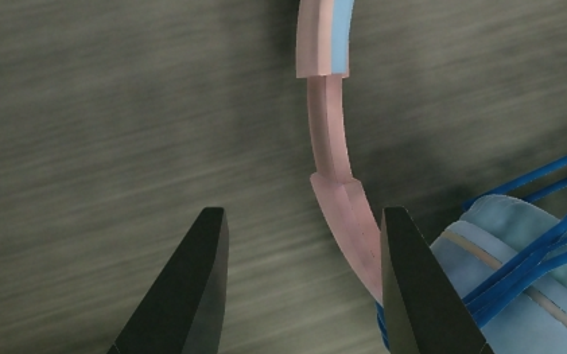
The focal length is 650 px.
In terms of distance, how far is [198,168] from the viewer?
0.187 m

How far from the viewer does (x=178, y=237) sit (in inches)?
7.54

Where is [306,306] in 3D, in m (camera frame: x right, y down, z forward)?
(0.007, 0.041, 0.207)

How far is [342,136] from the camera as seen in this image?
154 millimetres

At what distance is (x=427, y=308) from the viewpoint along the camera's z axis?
0.343 ft

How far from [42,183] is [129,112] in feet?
0.099

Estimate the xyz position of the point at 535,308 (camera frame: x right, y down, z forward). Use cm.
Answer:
(5.8, 3.0, 14.9)

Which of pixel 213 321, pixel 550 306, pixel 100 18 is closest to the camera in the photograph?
pixel 213 321

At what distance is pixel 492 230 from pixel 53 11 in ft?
0.413

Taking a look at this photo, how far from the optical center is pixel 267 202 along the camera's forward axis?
19.4 centimetres

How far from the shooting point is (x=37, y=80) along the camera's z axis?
171 mm

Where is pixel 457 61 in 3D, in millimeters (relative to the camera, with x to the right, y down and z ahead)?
(53, -35, 195)

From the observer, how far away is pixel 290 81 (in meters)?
0.186

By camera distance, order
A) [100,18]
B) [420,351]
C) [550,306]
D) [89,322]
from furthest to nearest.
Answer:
[89,322] > [100,18] > [550,306] > [420,351]

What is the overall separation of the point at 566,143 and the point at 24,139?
0.166 meters

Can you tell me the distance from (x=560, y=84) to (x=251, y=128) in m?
0.102

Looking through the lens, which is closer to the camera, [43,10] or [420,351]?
[420,351]

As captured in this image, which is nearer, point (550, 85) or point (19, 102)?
point (19, 102)

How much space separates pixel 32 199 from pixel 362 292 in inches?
4.05

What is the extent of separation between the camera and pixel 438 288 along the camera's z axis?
10.8 cm

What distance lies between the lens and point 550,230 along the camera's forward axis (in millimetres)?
151

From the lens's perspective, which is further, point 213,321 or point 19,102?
point 19,102

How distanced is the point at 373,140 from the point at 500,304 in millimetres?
67
